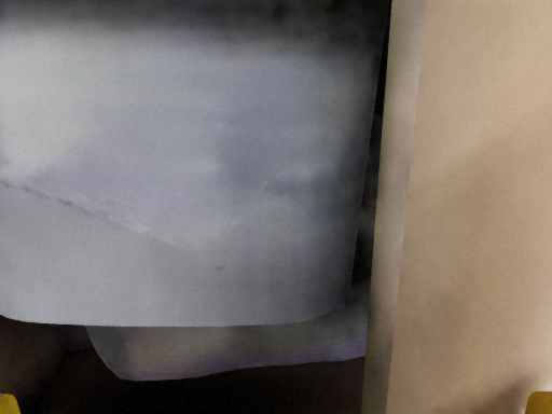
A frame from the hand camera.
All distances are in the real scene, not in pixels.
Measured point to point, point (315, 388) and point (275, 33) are 0.350 meters apart.
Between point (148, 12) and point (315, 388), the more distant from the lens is point (315, 388).
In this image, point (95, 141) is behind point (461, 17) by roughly 0.184 meters.
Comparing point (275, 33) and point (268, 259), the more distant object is point (268, 259).
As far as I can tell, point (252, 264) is 0.264 meters from the camera.
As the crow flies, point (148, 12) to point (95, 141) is 0.065 meters.
